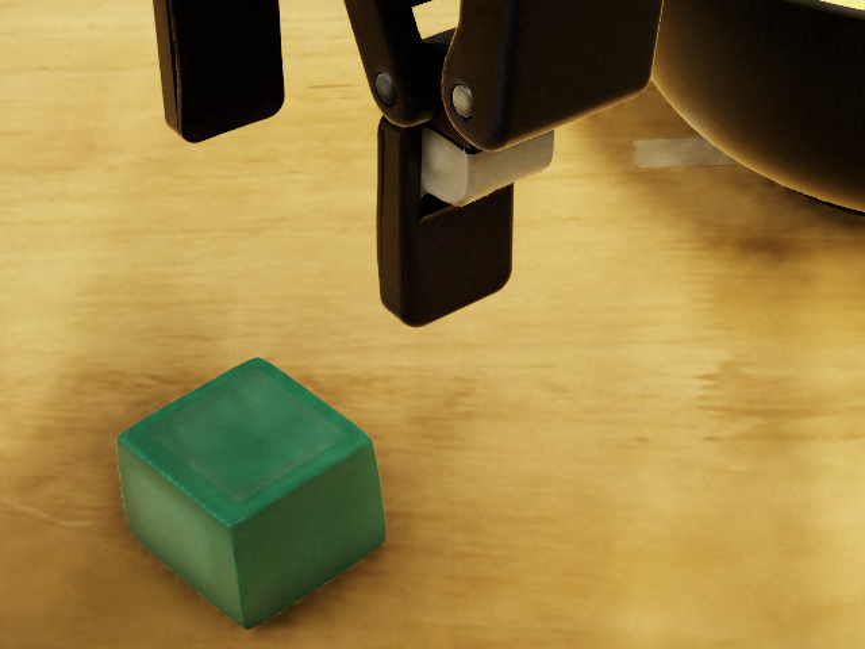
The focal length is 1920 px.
Width across the green block located at (268,502), please. Answer in millimeters. Digits only. -> 44
What's the range from the camera to the green block located at (268,502)? Answer in millimeters. Digits only. -> 321
